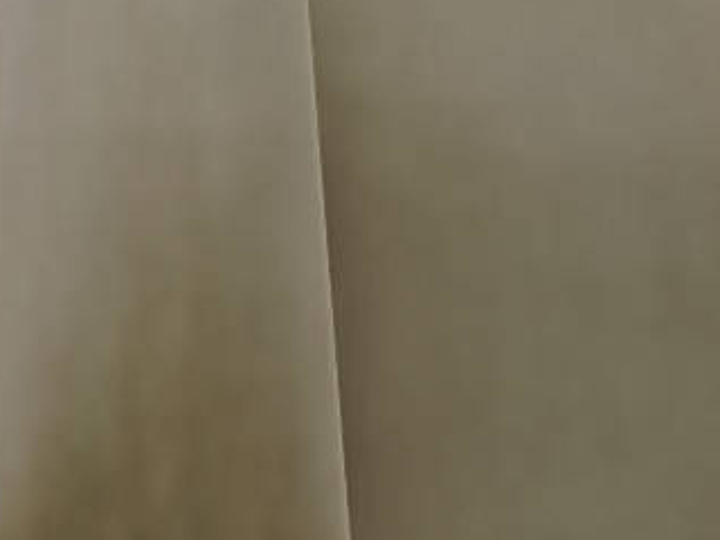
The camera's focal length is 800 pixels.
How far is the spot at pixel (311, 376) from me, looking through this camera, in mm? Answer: approx. 116 mm
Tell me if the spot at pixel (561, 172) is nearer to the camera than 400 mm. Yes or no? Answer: yes
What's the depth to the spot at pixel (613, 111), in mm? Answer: approx. 212 mm
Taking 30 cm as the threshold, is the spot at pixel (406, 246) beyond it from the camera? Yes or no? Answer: no
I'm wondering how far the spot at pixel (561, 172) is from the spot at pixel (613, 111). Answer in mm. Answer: approx. 22 mm
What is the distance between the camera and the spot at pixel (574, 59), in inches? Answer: approx. 8.5 in
